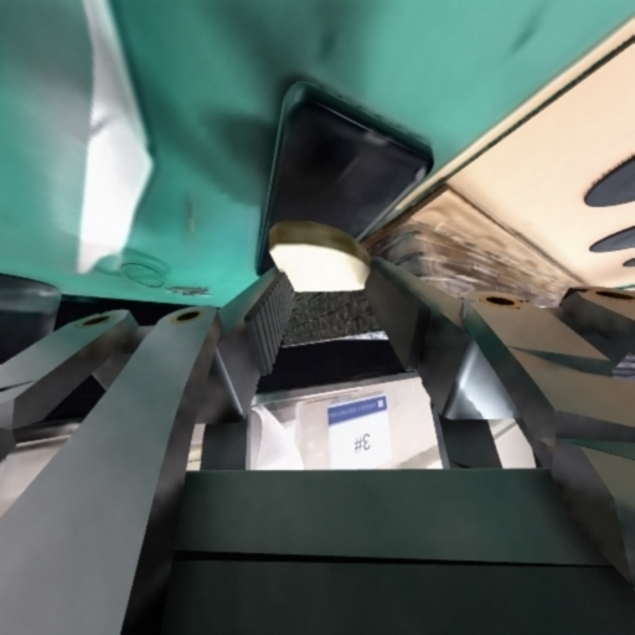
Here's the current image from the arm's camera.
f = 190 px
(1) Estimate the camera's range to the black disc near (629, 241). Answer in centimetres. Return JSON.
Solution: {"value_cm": 17.0}
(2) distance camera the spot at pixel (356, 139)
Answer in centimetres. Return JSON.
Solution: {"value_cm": 8.0}
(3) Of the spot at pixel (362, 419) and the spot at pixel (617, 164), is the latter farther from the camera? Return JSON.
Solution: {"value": false}
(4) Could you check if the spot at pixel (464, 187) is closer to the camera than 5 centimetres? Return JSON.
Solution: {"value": false}
